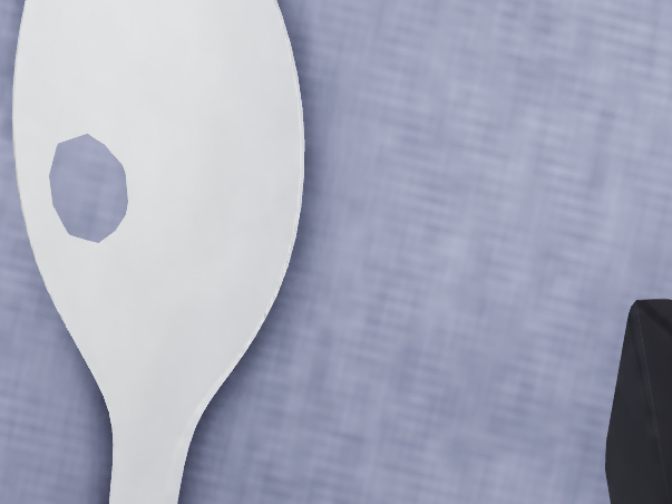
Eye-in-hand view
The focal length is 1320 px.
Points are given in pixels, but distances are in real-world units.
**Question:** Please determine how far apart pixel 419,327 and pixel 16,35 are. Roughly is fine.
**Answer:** 2 in

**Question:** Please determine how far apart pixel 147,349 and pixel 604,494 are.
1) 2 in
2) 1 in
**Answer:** 1

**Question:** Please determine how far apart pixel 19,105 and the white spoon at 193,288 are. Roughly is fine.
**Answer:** 1 in

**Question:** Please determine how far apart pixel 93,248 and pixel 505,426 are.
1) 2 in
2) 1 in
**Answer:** 1

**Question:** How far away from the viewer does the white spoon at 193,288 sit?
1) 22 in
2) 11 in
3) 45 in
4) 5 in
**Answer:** 4

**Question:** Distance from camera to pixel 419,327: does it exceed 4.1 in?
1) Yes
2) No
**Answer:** 1

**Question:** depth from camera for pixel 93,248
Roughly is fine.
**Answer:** 5 in

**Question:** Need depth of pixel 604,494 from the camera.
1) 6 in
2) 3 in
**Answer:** 1

